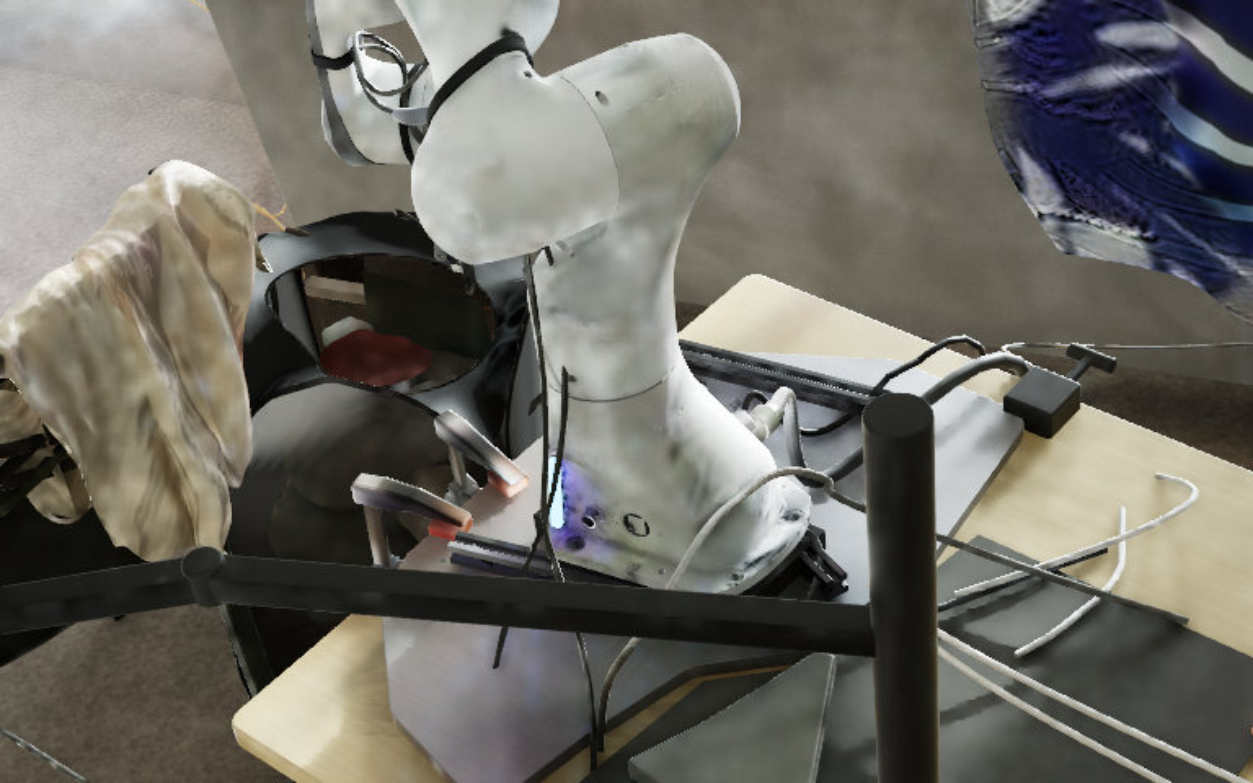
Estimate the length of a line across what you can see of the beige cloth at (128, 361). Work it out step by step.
True span ≈ 33.7 cm
Endpoints: (110, 536), (148, 176)
Span in the image = sqrt((148 - 110)^2 + (536 - 176)^2) = 362 px
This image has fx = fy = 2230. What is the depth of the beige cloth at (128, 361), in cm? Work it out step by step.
Depth = focal length * true span / span in the image = 2230 * 33.7 / 362 = 207.6 cm
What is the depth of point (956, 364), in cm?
196.5
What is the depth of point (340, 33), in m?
2.000
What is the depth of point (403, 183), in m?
3.084
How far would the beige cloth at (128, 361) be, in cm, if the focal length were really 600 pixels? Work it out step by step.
Depth = focal length * true span / span in the image = 600 * 33.7 / 362 = 55.9 cm
